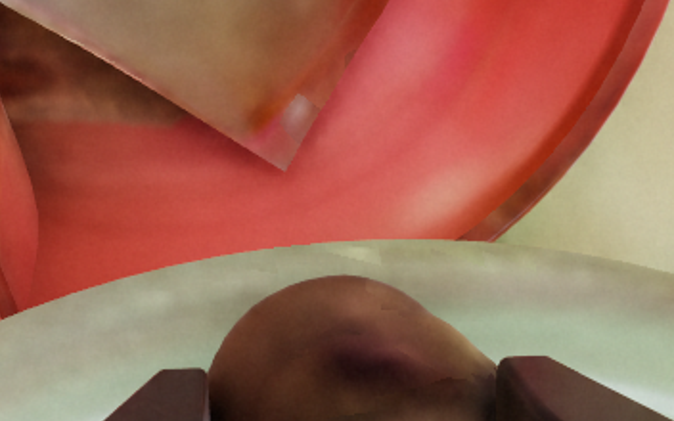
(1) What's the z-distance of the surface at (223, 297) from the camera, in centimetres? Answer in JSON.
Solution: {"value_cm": 14.3}
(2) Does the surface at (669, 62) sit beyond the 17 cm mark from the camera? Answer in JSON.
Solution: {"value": true}
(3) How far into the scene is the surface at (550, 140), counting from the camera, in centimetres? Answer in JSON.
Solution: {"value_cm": 16.7}
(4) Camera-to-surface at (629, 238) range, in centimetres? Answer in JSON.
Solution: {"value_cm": 22.6}
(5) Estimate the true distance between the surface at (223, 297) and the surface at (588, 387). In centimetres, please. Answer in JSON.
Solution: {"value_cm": 5.3}
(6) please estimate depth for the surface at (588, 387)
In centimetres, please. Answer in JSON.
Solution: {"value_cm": 10.2}
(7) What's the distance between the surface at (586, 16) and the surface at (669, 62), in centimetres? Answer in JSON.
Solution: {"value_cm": 5.0}
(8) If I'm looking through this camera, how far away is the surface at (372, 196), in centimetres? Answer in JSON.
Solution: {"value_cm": 19.8}
